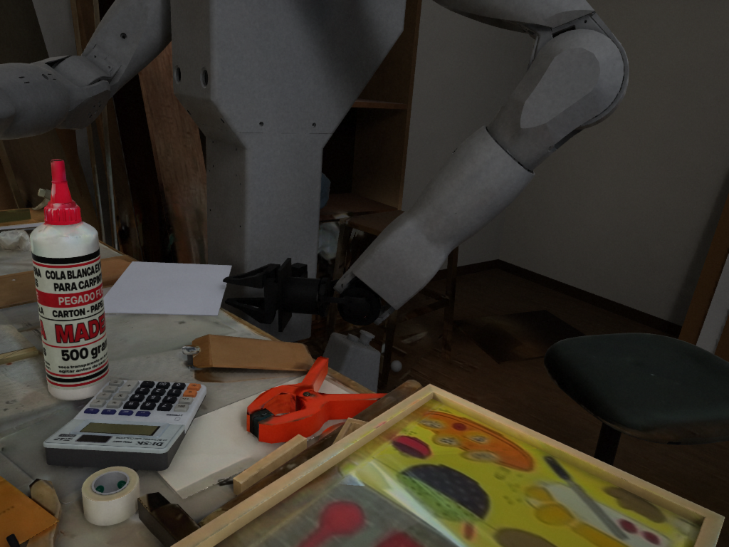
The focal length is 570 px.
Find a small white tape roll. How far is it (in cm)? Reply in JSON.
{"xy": [112, 487], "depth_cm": 46.9}
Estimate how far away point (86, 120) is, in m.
1.020
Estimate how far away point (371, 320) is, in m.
0.865
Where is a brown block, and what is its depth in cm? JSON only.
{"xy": [253, 351], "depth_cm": 70.6}
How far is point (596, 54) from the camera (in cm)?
64.3
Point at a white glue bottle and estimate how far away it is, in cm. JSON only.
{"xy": [74, 302], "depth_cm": 56.5}
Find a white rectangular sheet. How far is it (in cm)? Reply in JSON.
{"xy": [130, 295], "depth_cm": 87.2}
